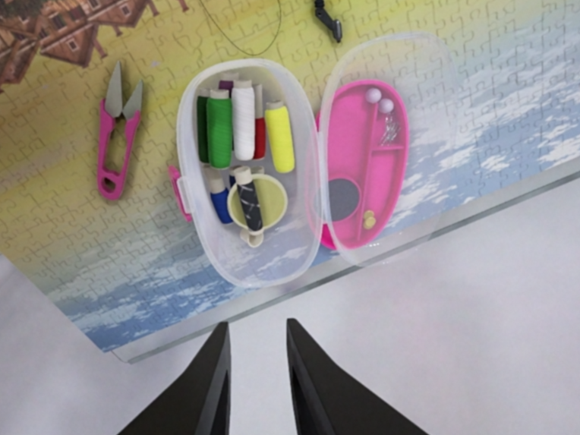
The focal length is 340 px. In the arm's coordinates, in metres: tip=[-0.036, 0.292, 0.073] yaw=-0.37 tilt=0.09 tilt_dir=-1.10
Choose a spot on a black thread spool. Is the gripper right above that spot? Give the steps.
Black thread spool: at (244, 178)
Where the gripper would land: (236, 180)
Offset right in the picture ≈ 0.006 m
Offset up in the picture ≈ 0.002 m
Picture right, in the arm's axes = (cos(yaw), sin(yaw)) = (cos(-0.37), sin(-0.37)) = (0.932, -0.362)
Picture up, in the arm's axes = (-sin(yaw), cos(yaw)) = (0.362, 0.932)
Move = offset right × picture right + offset up × picture up = 0.006 × (0.932, -0.362) + 0.002 × (0.362, 0.932) = (0.006, 0.000) m
Target = tip + move = (-0.036, 0.292) + (0.006, 0.000) = (-0.030, 0.292) m
Distance to move = √(0.006² + 0.000²) = 0.006 m
Lined up (within 0.02 m)? 0.006 < 0.02, so yes
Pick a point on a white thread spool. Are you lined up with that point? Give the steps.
White thread spool: at (244, 138)
Where the gripper would land: (236, 180)
Offset right in the picture ≈ 0.008 m
Offset up in the picture ≈ 0.029 m
Picture right, in the arm's axes = (cos(yaw), sin(yaw)) = (cos(-0.37), sin(-0.37)) = (0.932, -0.362)
Picture up, in the arm's axes = (-sin(yaw), cos(yaw)) = (0.362, 0.932)
Move = offset right × picture right + offset up × picture up = 0.008 × (0.932, -0.362) + 0.029 × (0.362, 0.932) = (0.018, 0.024) m
Target = tip + move = (-0.036, 0.292) + (0.018, 0.024) = (-0.018, 0.316) m
Distance to move = √(0.018² + 0.024²) = 0.030 m
Lined up (within 0.02 m)? 0.030 ≥ 0.02, so no
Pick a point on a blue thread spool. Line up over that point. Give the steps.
Blue thread spool: at (217, 181)
Where the gripper would land: (236, 180)
Offset right in the picture ≈ -0.014 m
Offset up in the picture ≈ -0.005 m
Picture right, in the arm's axes = (cos(yaw), sin(yaw)) = (cos(-0.37), sin(-0.37)) = (0.932, -0.362)
Picture up, in the arm's axes = (-sin(yaw), cos(yaw)) = (0.362, 0.932)
Move = offset right × picture right + offset up × picture up = -0.014 × (0.932, -0.362) + (-0.005) × (0.362, 0.932) = (-0.015, 0.000) m
Target = tip + move = (-0.036, 0.292) + (-0.015, 0.000) = (-0.051, 0.292) m
Distance to move = √((-0.015)² + 0.000²) = 0.015 m
Lined up before moving (within 0.02 m)? 0.015 < 0.02, so yes
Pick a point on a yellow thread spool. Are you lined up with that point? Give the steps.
Yellow thread spool: at (278, 125)
Where the gripper would land: (236, 180)
Offset right in the picture ≈ 0.032 m
Offset up in the picture ≈ 0.034 m
Picture right, in the arm's axes = (cos(yaw), sin(yaw)) = (cos(-0.37), sin(-0.37)) = (0.932, -0.362)
Picture up, in the arm's axes = (-sin(yaw), cos(yaw)) = (0.362, 0.932)
Move = offset right × picture right + offset up × picture up = 0.032 × (0.932, -0.362) + 0.034 × (0.362, 0.932) = (0.042, 0.020) m
Target = tip + move = (-0.036, 0.292) + (0.042, 0.020) = (0.006, 0.312) m
Distance to move = √(0.042² + 0.020²) = 0.047 m
Lined up (within 0.02 m)? 0.047 ≥ 0.02, so no
